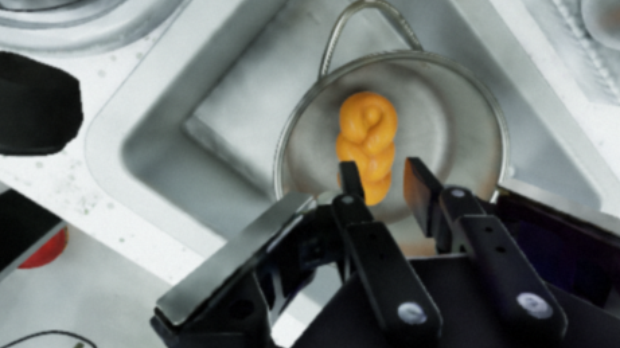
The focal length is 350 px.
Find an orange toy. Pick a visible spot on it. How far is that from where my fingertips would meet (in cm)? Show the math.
Where the fingertips would meet: at (379, 176), depth ≈ 17.1 cm
Orange toy: at (358, 113), depth ≈ 21.5 cm
Ahead = object depth - fingertip depth = 21.5 - 17.1 = 4.4 cm
Right of the fingertips ≈ -0.6 cm
Down from the fingertips ≈ -3.7 cm
Total distance = √(ahead² + right² + down²) = √(4.4² + (-0.6)² + (-3.7)²) = 5.8 cm
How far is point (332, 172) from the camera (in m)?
0.249
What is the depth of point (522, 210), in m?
0.114
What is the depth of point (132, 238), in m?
0.175
